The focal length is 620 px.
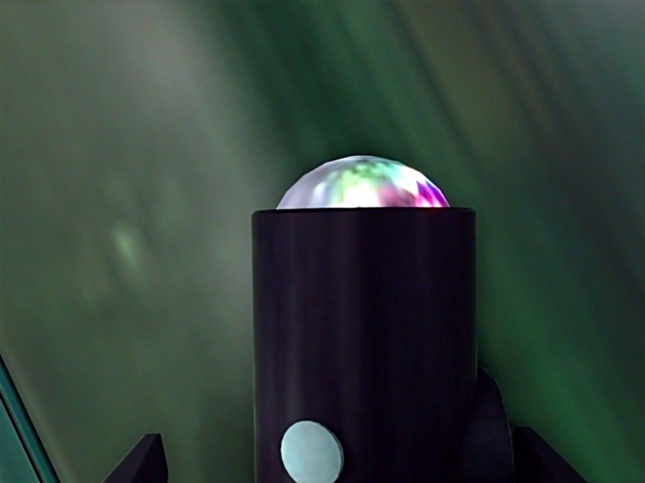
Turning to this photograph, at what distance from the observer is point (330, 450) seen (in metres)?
0.10

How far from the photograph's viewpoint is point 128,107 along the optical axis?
0.15 meters

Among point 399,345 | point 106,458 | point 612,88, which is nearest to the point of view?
point 399,345

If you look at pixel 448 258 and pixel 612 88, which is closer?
pixel 448 258

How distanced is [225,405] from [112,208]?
0.06 meters

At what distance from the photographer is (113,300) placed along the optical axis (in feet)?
0.51

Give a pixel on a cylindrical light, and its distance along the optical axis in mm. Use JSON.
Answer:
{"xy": [349, 349], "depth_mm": 103}

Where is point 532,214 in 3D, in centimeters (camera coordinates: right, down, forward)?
(4.7, -0.6, 14.0)

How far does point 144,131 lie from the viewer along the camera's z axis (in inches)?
6.06

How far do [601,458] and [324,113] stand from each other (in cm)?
10.0

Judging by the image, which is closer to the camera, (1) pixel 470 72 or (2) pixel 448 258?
(2) pixel 448 258

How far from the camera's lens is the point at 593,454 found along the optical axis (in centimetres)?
13.9

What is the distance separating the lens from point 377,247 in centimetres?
10.2

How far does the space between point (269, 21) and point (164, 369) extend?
3.49 inches

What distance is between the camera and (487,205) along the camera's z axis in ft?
0.46

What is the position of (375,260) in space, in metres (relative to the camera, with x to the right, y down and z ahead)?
(0.009, 0.003, 0.102)

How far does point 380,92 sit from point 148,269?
71mm

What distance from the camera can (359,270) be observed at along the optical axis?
10.2 cm
